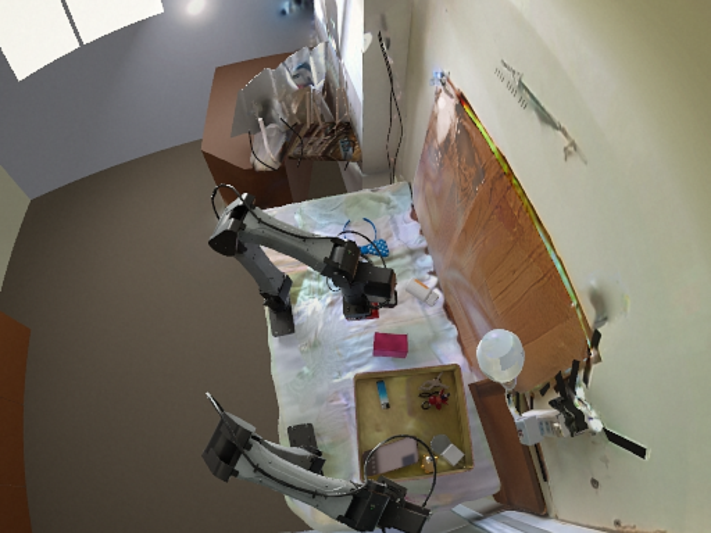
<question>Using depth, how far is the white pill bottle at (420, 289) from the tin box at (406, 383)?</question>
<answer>Approximately 279 millimetres.</answer>
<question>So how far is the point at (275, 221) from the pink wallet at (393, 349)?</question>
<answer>485 millimetres or so.</answer>
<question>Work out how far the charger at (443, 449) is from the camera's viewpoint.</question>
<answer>Close to 801 millimetres.</answer>
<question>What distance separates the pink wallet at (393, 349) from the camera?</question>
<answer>915 millimetres.</answer>
